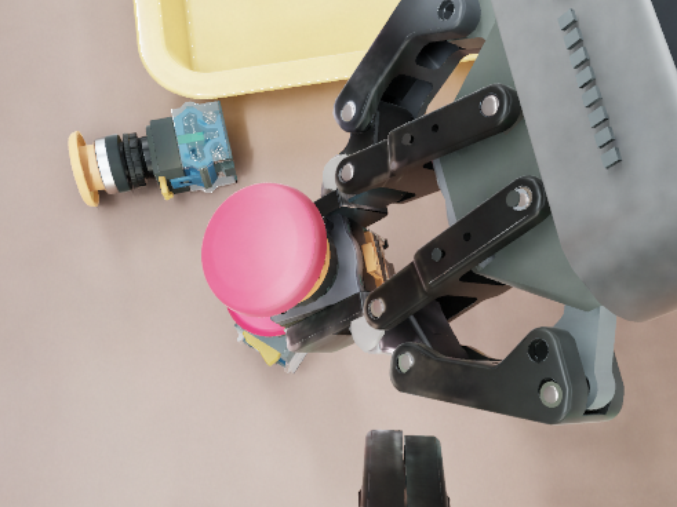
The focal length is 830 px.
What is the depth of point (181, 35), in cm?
45.7
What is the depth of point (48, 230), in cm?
43.7
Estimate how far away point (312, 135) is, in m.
0.45
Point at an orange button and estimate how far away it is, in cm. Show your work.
Location: (124, 164)
Opposite edges: (73, 174), (228, 140)
Size in the image = √((228 - 73)² + (174 - 140)²) = 159 px
Actual size ≈ 7.7 cm
Distance = focal length · actual size / size in the image = 830 · 7.7 / 159 = 40.2 cm
